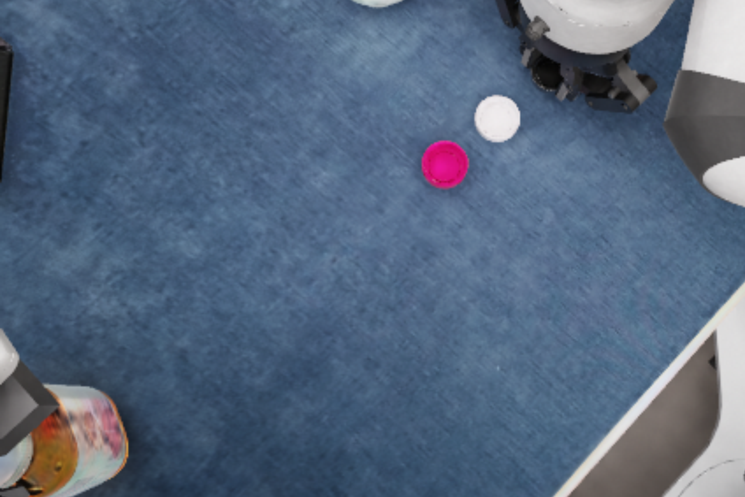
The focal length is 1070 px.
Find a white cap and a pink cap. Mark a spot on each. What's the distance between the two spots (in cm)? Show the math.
White cap: pixel (492, 127), depth: about 78.0 cm
Pink cap: pixel (440, 171), depth: about 77.0 cm
Offset across the image: about 5.0 cm
Depth offset = 78.0 - 77.0 = 1.0 cm
Total distance = sqrt(offset across the image^2 + depth offset^2) = sqrt(5.0^2 + 1.0^2) = 5.1 cm
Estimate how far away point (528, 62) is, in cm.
76.2
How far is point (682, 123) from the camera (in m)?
0.473
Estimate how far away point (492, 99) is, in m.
0.778
